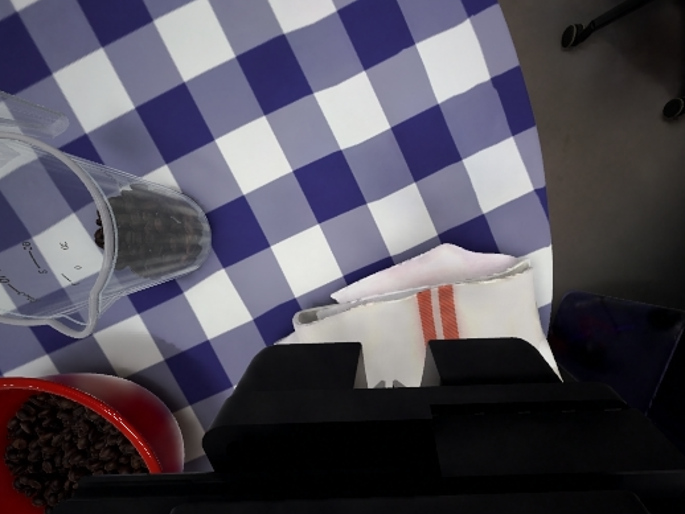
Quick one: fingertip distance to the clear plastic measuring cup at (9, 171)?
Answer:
0.220 m
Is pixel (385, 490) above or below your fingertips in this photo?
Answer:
below
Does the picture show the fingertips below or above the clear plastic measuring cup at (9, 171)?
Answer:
below
